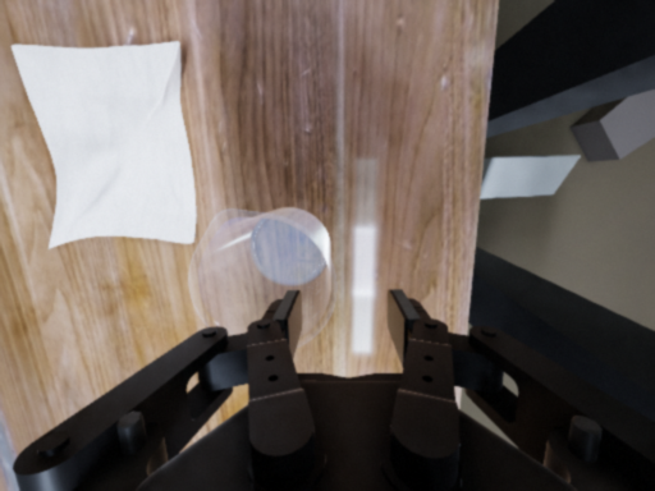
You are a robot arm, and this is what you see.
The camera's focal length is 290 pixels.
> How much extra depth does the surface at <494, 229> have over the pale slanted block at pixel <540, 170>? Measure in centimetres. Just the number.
35
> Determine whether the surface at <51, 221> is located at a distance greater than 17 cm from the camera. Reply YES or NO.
YES
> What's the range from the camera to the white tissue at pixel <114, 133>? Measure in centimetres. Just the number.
22
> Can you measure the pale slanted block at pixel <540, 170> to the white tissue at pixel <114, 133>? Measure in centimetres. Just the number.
90
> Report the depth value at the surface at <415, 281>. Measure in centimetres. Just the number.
25
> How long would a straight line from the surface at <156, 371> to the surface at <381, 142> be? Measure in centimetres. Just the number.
20
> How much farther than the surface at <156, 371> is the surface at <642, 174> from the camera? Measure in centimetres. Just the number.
95
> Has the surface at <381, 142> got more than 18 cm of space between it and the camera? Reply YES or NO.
YES
